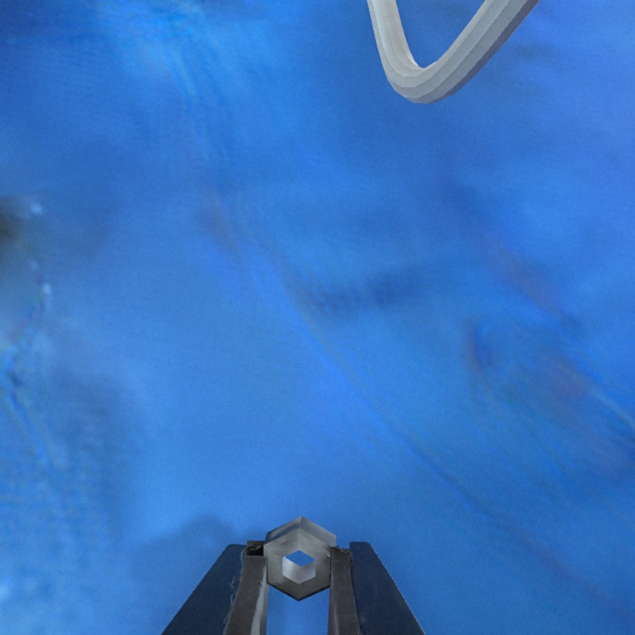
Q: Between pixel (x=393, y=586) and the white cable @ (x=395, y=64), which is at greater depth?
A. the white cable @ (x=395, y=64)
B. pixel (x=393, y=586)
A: A.
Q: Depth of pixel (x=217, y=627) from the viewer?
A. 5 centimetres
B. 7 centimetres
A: B.
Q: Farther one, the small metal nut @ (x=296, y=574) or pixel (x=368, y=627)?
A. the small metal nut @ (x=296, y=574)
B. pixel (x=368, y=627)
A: A.
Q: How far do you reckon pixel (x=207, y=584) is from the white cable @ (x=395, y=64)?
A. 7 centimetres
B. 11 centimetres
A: A.
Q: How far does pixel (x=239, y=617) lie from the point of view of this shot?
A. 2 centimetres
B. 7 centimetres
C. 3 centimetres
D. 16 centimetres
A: B.
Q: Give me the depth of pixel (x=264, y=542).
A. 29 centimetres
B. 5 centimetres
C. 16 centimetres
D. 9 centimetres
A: D.
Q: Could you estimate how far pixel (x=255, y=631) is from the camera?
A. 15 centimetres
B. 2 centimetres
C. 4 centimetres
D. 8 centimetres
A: D.
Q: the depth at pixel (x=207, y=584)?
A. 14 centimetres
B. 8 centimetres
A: B.
